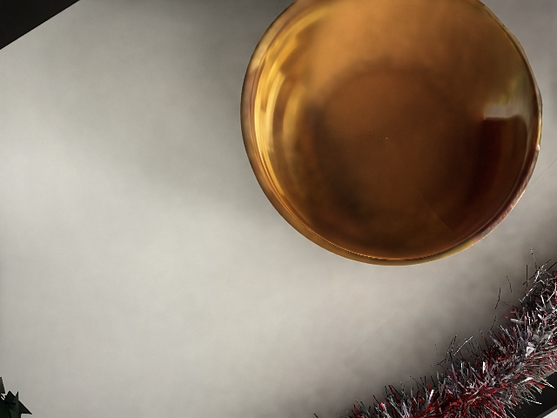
Input: How far is the red silver tinsel garland located at x=452, y=404 from me, looking through this camera in feet? Round it.
Output: Maybe 4 ft.
Input: In this picture, how far from the camera is the wooden bowl located at x=367, y=89 in feet? Round it.
Output: It's roughly 4 ft from the lens.
Input: Estimate depth: the spot at pixel x=150, y=276. Report lengths in feet. Round it.
Output: 4 ft.
Input: distance from camera to the spot at pixel x=479, y=146 in feet? Round it.
Output: Roughly 4 ft.
Input: Camera-to-spot at pixel x=342, y=316 range in feet? Round it.
Output: Maybe 4 ft.
